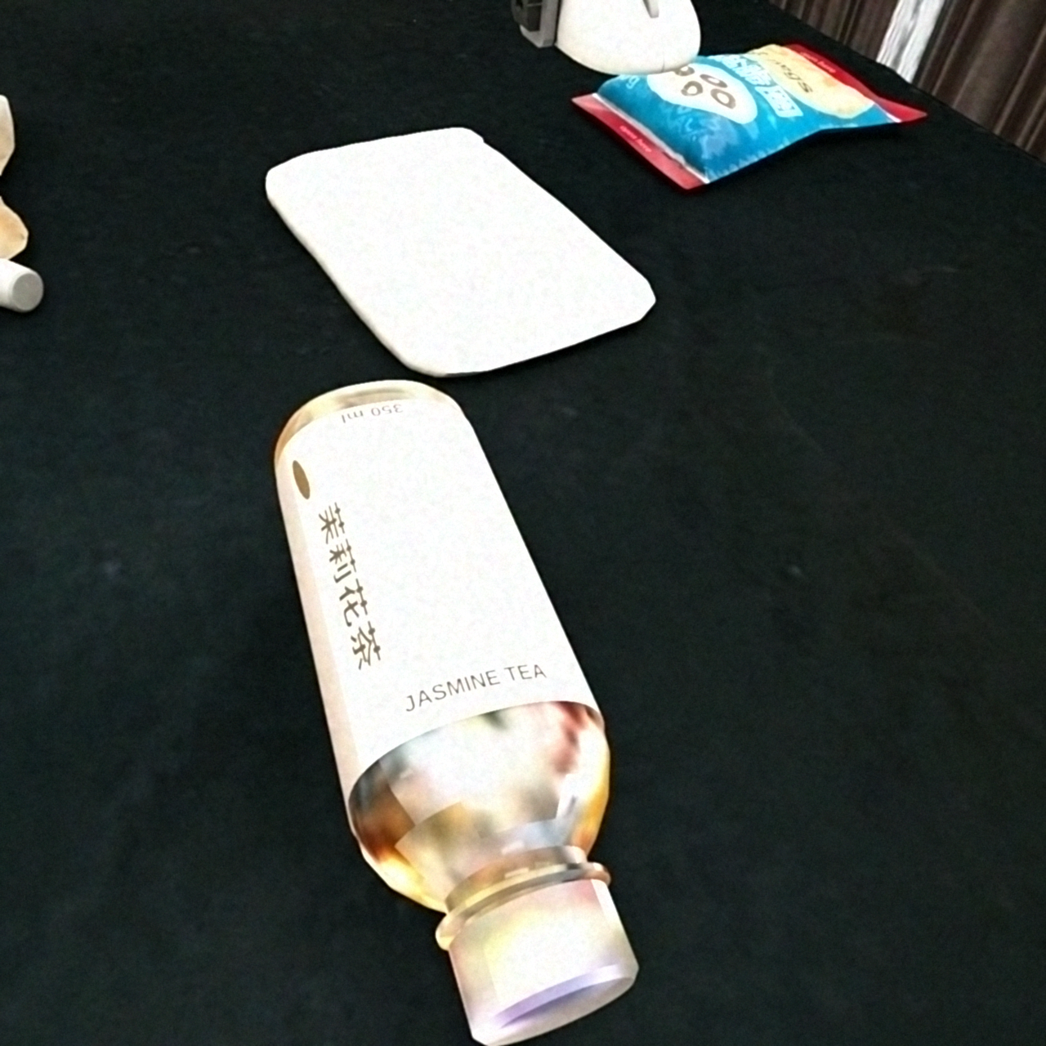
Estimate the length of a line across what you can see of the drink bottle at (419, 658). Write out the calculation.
Physical size ~ 6.2 cm
Edge pixels: (322, 697), (552, 606)
Size in the image = sqrt((552 - 322)**2 + (697 - 606)**2) = 247 px
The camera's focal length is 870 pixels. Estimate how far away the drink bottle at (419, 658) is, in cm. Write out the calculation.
Distance = focal length * physical size / size in the image = 870 * 6.2 / 247 = 21.8 cm
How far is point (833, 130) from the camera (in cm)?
55.1
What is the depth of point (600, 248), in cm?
42.4
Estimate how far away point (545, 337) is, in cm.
37.8
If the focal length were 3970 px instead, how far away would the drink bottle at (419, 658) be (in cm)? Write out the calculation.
Distance = focal length * physical size / size in the image = 3970 * 6.2 / 247 = 99.7 cm
